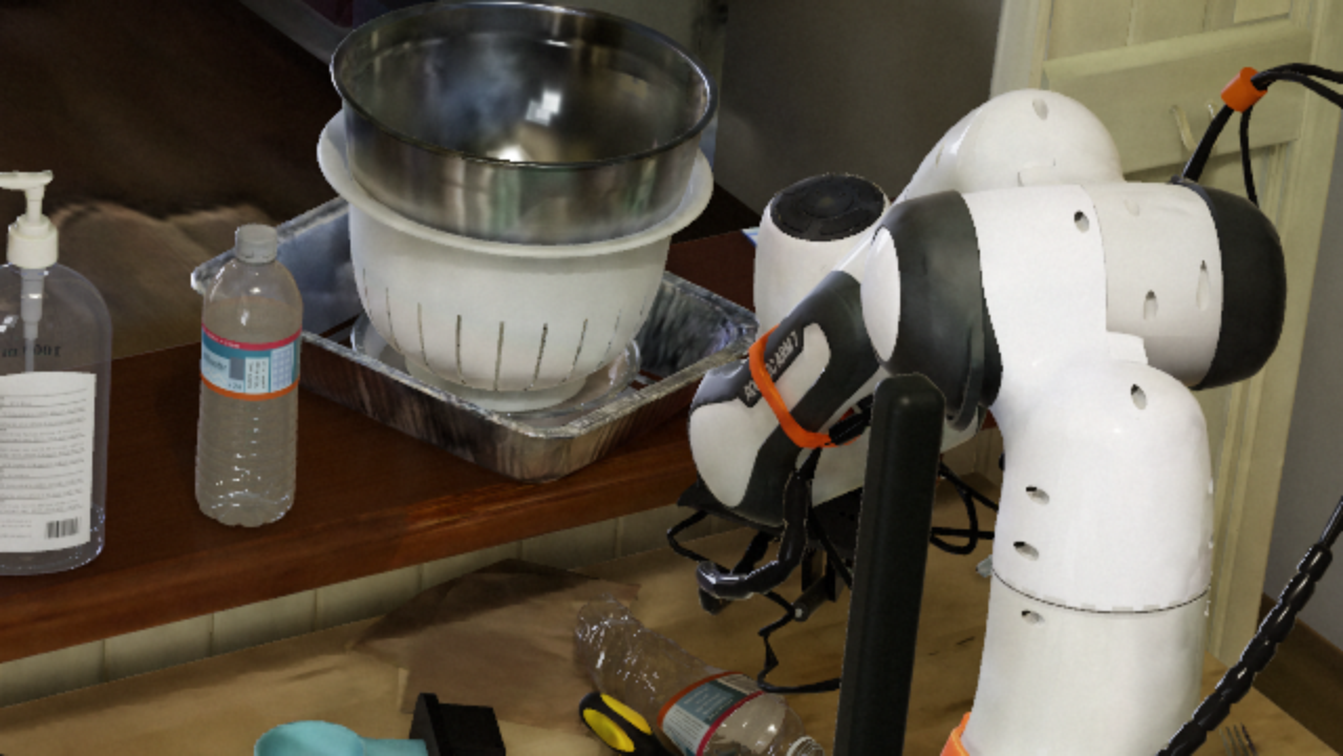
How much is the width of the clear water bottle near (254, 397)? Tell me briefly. The estimated width of the clear water bottle near (254, 397) is 0.06 m.
